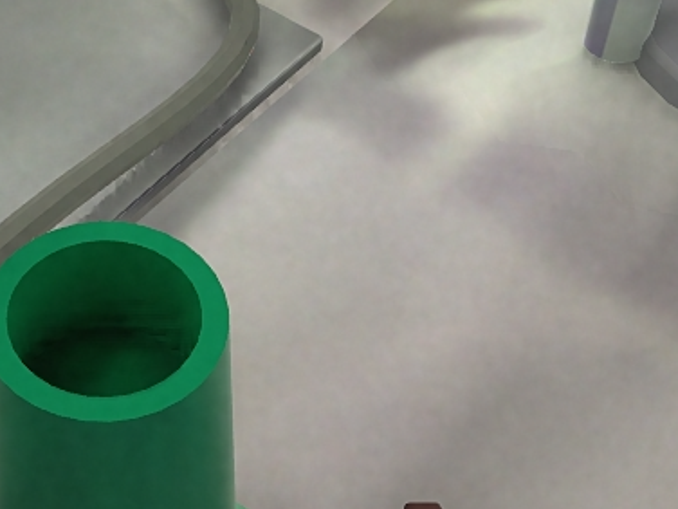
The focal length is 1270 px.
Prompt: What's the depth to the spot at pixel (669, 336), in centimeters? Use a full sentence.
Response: Measured from the camera, the spot at pixel (669, 336) is 24.7 cm away.

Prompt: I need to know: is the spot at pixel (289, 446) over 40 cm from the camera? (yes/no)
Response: no

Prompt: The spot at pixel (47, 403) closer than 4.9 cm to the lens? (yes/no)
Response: no

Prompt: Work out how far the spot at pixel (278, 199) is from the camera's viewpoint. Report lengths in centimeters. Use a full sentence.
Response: From the viewpoint of this photo, the spot at pixel (278, 199) is 25.6 cm away.

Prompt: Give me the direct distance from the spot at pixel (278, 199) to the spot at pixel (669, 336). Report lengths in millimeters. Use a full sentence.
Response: Measured in 3D, the distance from the spot at pixel (278, 199) to the spot at pixel (669, 336) is 77 mm.

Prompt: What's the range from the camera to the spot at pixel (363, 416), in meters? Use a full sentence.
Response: The range from the camera to the spot at pixel (363, 416) is 0.226 m.

